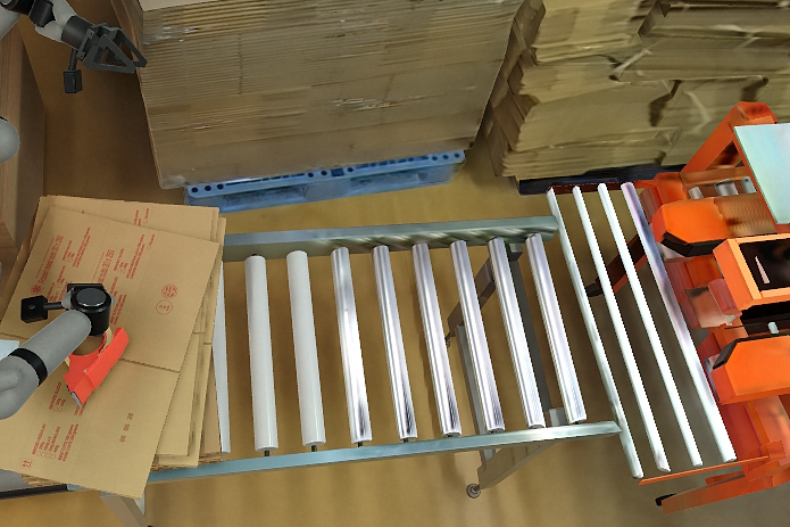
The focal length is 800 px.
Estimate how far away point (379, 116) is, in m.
2.565
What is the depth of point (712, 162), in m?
2.188
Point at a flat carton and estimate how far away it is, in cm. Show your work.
Location: (208, 420)
Edges: (209, 365), (209, 453)
Size in the image = 453 - 365 = 88 px
Real size ≈ 17.3 cm
Depth = focal length × real size / size in the image = 800 × 17.3 / 88 = 157.3 cm
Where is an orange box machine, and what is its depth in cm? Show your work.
Location: (708, 254)
Edges: (666, 172), (763, 489)
Size in the image = √((763 - 666)² + (489 - 172)²) = 332 px
Real size ≈ 84.3 cm
Depth = focal length × real size / size in the image = 800 × 84.3 / 332 = 203.1 cm
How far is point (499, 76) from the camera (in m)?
2.692
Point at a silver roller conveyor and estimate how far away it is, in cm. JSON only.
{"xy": [512, 455], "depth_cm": 212.6}
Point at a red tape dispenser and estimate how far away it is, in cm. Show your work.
Location: (98, 361)
Edges: (68, 389), (119, 327)
Size in the image = √((119 - 68)² + (389 - 327)²) = 80 px
Real size ≈ 14.5 cm
Depth = focal length × real size / size in the image = 800 × 14.5 / 80 = 145.0 cm
